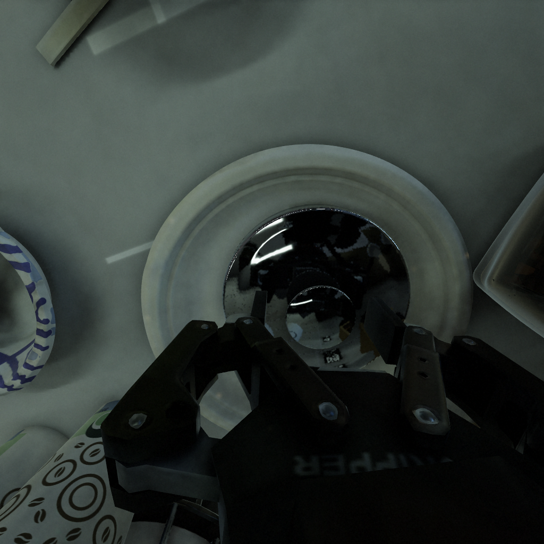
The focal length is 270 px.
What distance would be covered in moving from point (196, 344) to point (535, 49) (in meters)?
0.240

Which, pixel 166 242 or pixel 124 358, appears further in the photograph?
pixel 124 358

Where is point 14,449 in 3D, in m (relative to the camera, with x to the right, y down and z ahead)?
(-0.212, 0.146, 0.219)

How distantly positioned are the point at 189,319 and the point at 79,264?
0.294 feet

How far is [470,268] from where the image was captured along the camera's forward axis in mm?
171

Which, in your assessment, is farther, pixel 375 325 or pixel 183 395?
pixel 375 325

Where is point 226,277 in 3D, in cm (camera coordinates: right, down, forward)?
(-3.0, 0.4, 17.7)

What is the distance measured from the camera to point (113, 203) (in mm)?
182

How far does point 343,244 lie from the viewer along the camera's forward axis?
167 mm

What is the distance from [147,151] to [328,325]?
0.158m

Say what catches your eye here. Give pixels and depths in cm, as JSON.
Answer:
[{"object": "light tan utensil", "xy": [67, 33], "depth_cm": 15.0}]

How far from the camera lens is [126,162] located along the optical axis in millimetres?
174

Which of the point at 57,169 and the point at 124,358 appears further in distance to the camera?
the point at 124,358

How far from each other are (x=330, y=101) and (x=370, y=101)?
0.078ft

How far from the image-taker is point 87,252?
19.3 centimetres

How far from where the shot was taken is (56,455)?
182 mm

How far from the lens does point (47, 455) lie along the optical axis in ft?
0.744

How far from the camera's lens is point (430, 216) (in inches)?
6.27
